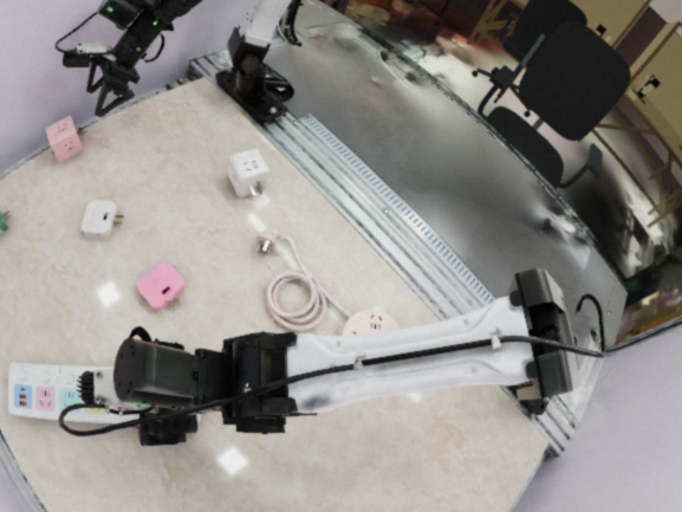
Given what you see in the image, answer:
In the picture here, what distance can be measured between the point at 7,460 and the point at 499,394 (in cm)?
84.2

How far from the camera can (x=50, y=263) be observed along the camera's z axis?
1.431ft

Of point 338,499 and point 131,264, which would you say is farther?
point 131,264

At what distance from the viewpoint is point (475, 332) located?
0.734 feet

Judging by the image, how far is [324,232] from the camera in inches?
23.97

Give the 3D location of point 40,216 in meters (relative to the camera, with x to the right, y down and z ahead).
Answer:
(-0.538, -0.067, 0.460)

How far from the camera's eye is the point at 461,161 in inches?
31.74

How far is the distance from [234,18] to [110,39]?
326 mm

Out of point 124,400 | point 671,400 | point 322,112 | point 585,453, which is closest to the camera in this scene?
point 124,400

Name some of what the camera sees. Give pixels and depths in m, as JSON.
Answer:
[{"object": "light pink cube socket adapter", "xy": [62, 131], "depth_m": 0.479}, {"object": "bright pink plug adapter", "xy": [162, 291], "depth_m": 0.467}, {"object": "white cube socket adapter", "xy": [252, 177], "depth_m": 0.557}, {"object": "white plug adapter", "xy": [101, 212], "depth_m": 0.486}, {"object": "pink round power strip cord", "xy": [268, 235], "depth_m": 0.533}]

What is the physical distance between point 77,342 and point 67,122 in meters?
0.418

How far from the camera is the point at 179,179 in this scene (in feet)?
1.887

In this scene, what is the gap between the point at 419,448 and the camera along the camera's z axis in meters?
0.479

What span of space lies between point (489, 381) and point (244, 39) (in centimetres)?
65.7

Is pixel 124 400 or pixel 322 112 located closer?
pixel 124 400

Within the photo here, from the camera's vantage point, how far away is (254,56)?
581 millimetres

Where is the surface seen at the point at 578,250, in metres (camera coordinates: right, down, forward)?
(0.650, -0.013, 0.803)

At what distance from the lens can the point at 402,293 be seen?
0.597 m
